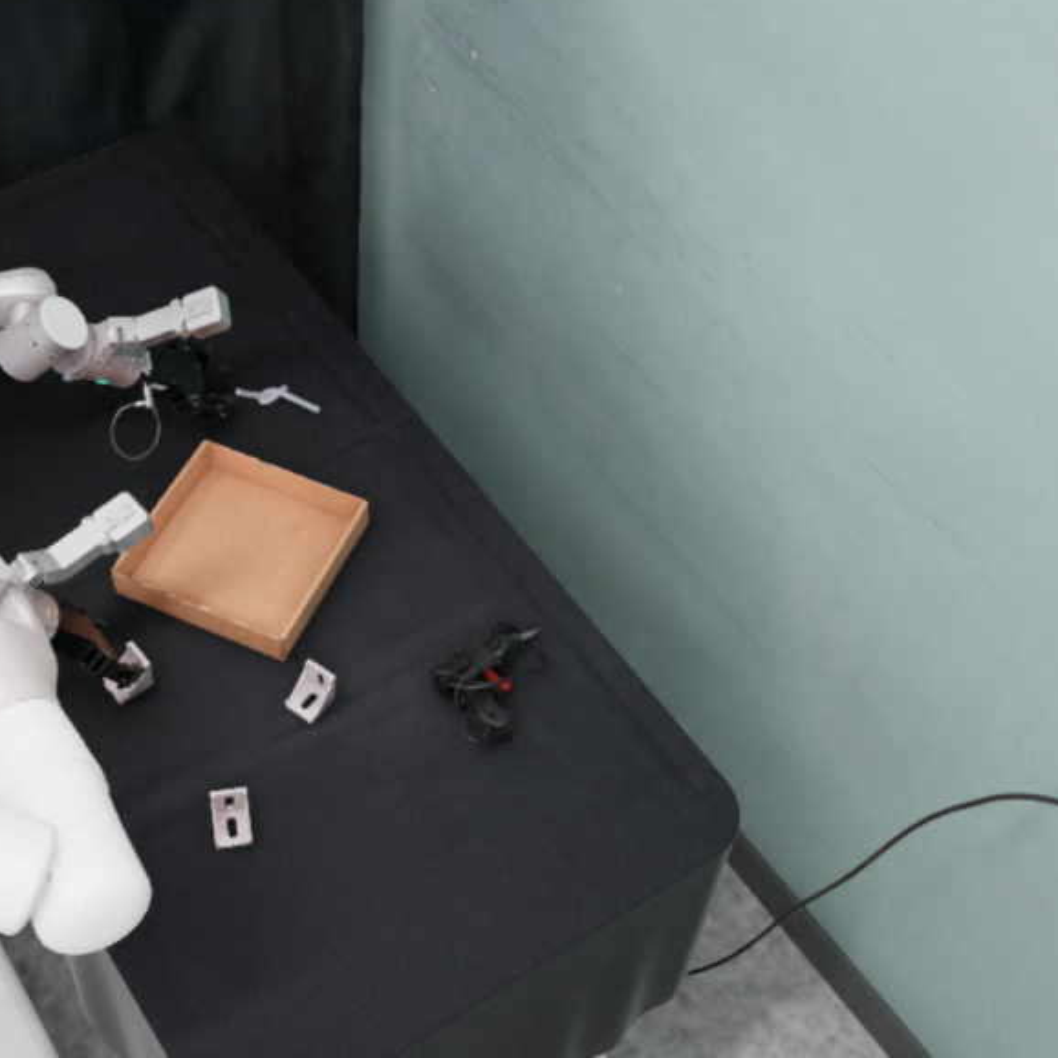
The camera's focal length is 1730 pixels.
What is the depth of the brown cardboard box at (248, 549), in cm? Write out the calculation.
Real size ≈ 21.2 cm
Edges: (154, 510), (330, 583)
Size in the image = √((330 - 154)² + (583 - 510)²) = 191 px
Distance from the camera = focal length × real size / size in the image = 1730 × 21.2 / 191 = 192.0 cm
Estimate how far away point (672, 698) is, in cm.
241.9
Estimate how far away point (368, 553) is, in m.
1.87
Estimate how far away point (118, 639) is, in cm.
179.6
